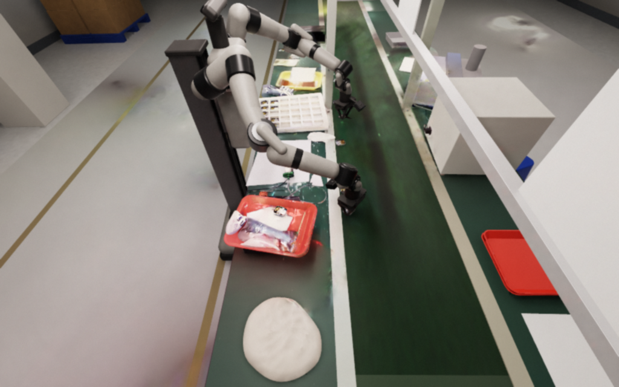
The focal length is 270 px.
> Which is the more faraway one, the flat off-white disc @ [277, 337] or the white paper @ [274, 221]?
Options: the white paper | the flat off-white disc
the white paper
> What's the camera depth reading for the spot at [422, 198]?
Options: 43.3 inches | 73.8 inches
43.3 inches
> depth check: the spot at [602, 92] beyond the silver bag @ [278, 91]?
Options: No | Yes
No
